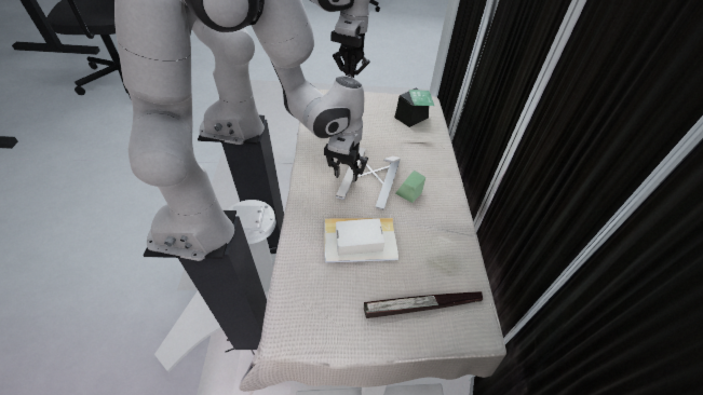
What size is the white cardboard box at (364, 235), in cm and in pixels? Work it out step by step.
True size ≈ 13.3 cm
Opposite edges: (336, 238), (383, 234)
Apparent size = √((383 - 336)² + (238 - 234)²) = 47 px
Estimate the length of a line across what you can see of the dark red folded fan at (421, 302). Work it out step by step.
True size ≈ 32.4 cm
Opposite edges: (363, 310), (482, 295)
Apparent size = √((482 - 363)² + (310 - 295)²) = 120 px
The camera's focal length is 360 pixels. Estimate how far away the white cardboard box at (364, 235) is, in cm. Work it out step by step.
Distance = focal length × true size / apparent size = 360 × 13.3 / 47 = 101.9 cm
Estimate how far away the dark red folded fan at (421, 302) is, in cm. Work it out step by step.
Distance = focal length × true size / apparent size = 360 × 32.4 / 120 = 97.2 cm
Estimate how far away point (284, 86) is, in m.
0.904
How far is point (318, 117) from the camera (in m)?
0.888
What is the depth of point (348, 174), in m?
1.201
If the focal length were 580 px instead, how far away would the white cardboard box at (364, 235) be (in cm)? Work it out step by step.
Distance = focal length × true size / apparent size = 580 × 13.3 / 47 = 164.1 cm
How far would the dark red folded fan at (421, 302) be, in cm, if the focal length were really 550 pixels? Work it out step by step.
Distance = focal length × true size / apparent size = 550 × 32.4 / 120 = 148.5 cm
